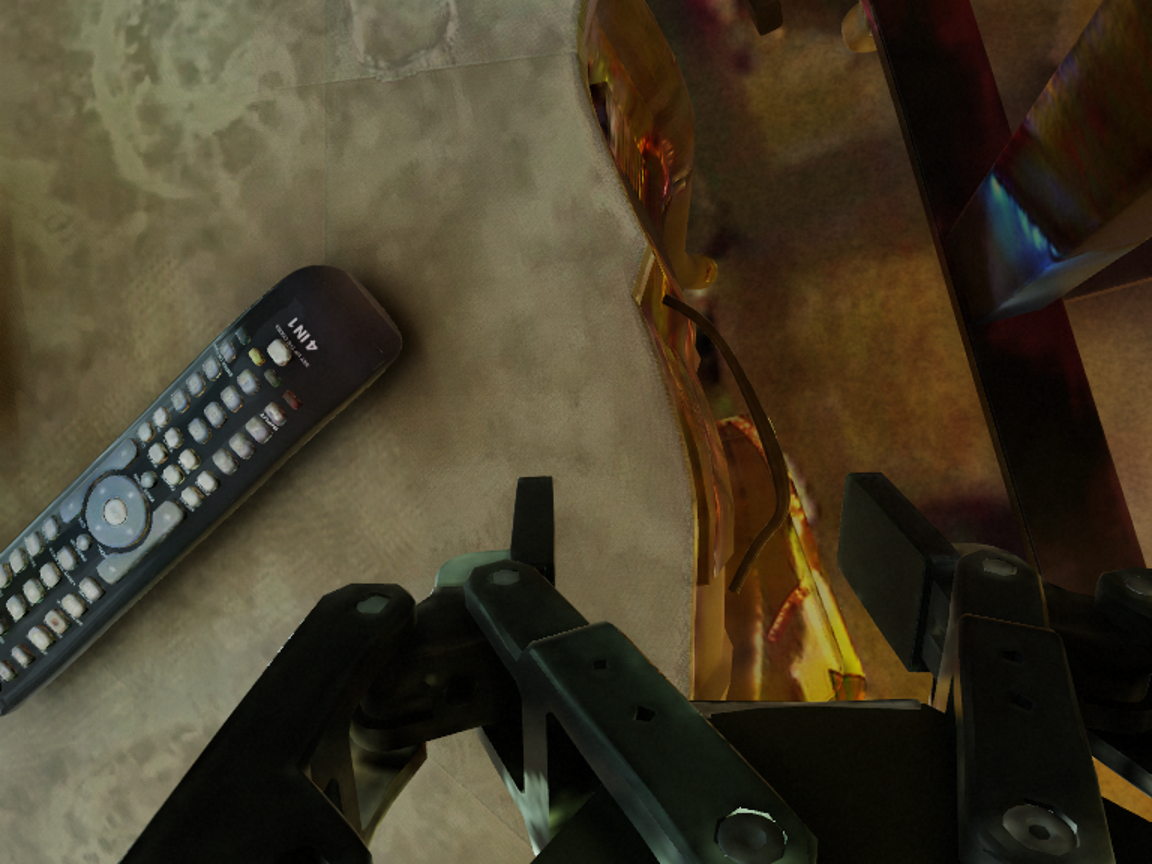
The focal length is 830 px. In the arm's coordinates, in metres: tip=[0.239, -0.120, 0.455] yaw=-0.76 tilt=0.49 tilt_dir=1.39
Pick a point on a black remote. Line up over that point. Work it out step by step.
Black remote: pixel (252, 389)
Where the gripper would land: (760, 482)
Error right in the image: about -0.153 m
Error up in the image: about 0.037 m
Image right, in the arm's axes = (cos(yaw), sin(yaw)) = (cos(-0.76), sin(-0.76)) = (0.725, -0.689)
Image up, in the arm's axes = (-sin(yaw), cos(yaw)) = (0.689, 0.725)
Move = error right * image right + error up * image up = -0.153 * (0.725, -0.689) + 0.037 * (0.689, 0.725) = (-0.085, 0.132) m
New position = tip + move = (0.239, -0.120) + (-0.085, 0.132) = (0.154, 0.012) m
Distance to move = sqrt((-0.085)^2 + 0.132^2) = 0.157 m
Lined up already (within 0.02 m)? 0.157 >= 0.02, so no
